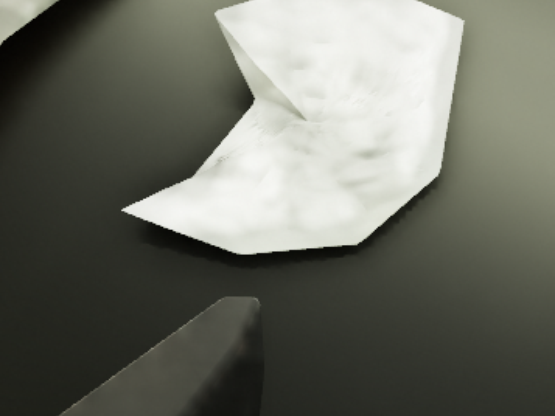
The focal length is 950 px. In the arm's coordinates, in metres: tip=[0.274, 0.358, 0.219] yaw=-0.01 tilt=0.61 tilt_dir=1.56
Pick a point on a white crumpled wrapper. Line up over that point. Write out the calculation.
White crumpled wrapper: pixel (325, 145)
Spot straight below the gripper: (418, 362)
Error right in the image ≈ -0.023 m
Error up in the image ≈ 0.052 m
Image right, in the arm's axes = (cos(yaw), sin(yaw)) = (cos(-0.01), sin(-0.01)) = (1.000, -0.010)
Image up, in the arm's axes = (-sin(yaw), cos(yaw)) = (0.010, 1.000)
Move = error right × image right + error up × image up = -0.023 × (1.000, -0.010) + 0.052 × (0.010, 1.000) = (-0.022, 0.052) m
New position = tip + move = (0.274, 0.358) + (-0.022, 0.052) = (0.252, 0.410) m
Length of the move = √((-0.022)² + 0.052²) = 0.056 m
Lined up already (within 0.02 m)? 0.056 ≥ 0.02, so no
